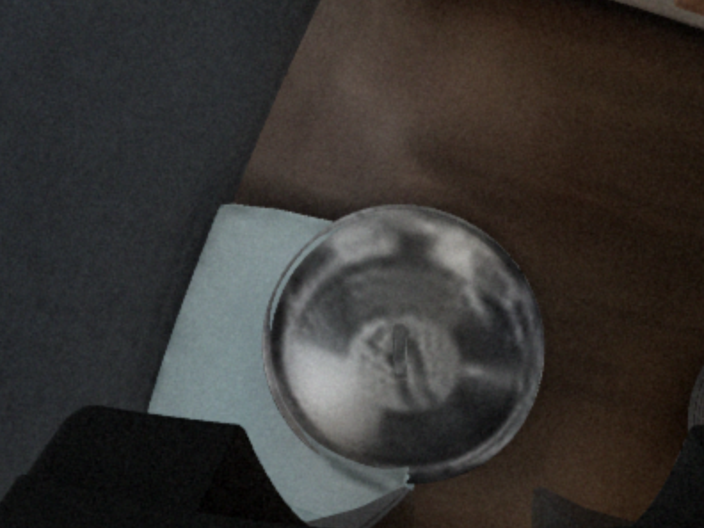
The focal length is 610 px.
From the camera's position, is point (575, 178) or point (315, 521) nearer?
point (315, 521)

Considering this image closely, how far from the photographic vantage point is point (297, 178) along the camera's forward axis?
0.22m

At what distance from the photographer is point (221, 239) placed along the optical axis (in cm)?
20.3

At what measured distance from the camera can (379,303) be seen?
7.69 inches

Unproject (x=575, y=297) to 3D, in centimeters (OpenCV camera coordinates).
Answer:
(7.5, 1.3, 19.6)

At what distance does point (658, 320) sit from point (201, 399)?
160 millimetres

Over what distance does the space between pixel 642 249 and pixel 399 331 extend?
0.09 m

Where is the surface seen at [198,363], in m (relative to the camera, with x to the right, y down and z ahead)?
(-0.053, 0.034, 0.204)

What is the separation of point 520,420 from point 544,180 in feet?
0.27

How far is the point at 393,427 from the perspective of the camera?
0.19 metres

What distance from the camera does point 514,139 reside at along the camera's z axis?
0.669 feet

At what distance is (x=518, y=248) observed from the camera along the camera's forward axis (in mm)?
201

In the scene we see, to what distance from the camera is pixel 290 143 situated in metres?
0.22

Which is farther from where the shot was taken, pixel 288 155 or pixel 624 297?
pixel 288 155

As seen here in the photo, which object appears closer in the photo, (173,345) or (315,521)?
(315,521)

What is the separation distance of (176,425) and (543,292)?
0.17m

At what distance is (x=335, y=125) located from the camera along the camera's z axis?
8.50 inches
